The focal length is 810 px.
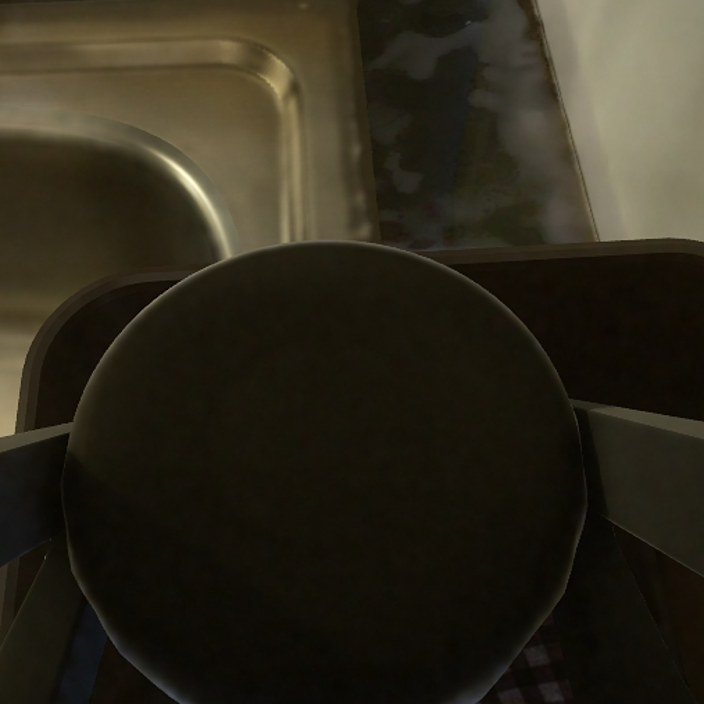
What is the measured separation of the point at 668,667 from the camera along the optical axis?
3.12 inches

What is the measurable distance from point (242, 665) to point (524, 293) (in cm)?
16.6

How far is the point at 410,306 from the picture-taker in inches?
3.36

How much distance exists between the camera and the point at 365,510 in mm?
74

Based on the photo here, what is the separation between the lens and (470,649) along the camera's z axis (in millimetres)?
68

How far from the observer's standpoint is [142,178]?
1.249ft

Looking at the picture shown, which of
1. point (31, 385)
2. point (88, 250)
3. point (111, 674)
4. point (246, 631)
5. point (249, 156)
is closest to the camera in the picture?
point (246, 631)

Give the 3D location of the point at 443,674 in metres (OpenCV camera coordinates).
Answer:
(0.008, 0.027, 0.067)

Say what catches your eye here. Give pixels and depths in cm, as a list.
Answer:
- black cylinder (245, 533): 7.3 cm

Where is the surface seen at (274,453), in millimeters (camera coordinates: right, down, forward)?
(-7, 10, 77)

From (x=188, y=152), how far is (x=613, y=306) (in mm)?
216

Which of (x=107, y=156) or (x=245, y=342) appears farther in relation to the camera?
(x=107, y=156)

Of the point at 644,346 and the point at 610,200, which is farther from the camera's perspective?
the point at 610,200

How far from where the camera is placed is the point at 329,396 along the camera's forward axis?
80 millimetres

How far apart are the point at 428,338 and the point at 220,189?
0.949ft

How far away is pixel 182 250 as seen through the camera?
0.411 m

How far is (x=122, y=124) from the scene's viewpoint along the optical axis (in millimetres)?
373

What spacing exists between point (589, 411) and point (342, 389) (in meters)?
0.024
